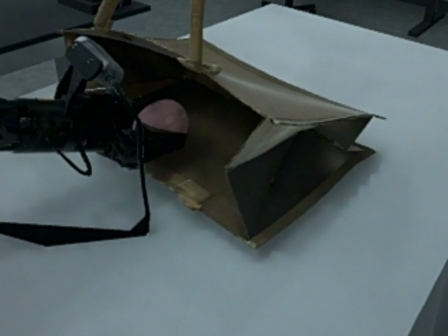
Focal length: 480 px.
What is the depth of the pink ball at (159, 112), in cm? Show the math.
Physical size ~ 5.9 cm
Edges: (142, 109), (187, 118)
Apparent size = sqrt((187 - 142)**2 + (118 - 109)**2) = 46 px
Depth = focal length * physical size / apparent size = 480 * 5.9 / 46 = 61.6 cm
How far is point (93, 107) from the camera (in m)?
0.516
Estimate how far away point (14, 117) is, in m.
0.456
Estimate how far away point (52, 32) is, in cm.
80.1
